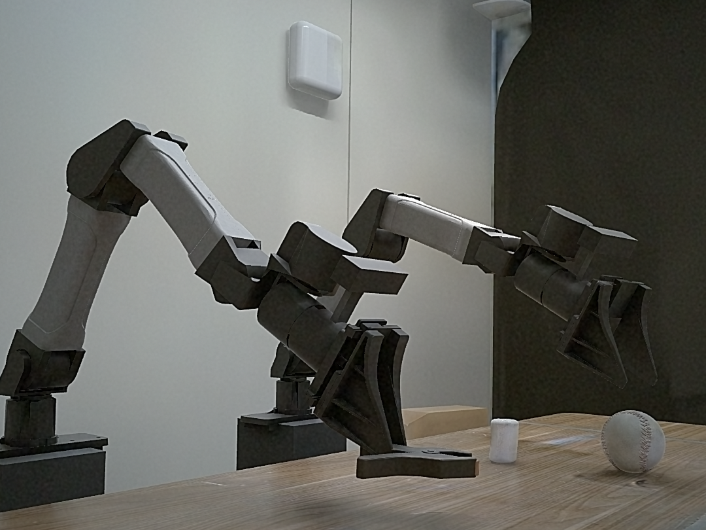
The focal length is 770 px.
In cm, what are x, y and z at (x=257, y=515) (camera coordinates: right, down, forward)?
(-8.6, 22.5, 68.7)

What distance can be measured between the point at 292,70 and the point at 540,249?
4.248ft

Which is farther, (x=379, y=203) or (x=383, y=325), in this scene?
(x=379, y=203)

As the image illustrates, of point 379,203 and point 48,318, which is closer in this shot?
point 48,318

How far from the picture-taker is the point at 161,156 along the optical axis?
88.4cm

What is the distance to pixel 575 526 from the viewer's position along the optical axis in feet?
2.211

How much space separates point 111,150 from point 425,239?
0.478 metres

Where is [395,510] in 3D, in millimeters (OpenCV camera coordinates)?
(40, 229, 715)

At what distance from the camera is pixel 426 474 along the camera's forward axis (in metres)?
0.672

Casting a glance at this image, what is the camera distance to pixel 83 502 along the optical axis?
0.718 m

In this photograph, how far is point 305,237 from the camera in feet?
2.537

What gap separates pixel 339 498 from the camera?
760 mm

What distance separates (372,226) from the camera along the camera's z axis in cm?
120.4

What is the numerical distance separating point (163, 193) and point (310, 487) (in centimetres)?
36.8

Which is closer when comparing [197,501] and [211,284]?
[197,501]

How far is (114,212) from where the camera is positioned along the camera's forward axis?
3.109ft

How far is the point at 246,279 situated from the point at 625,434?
1.570 ft
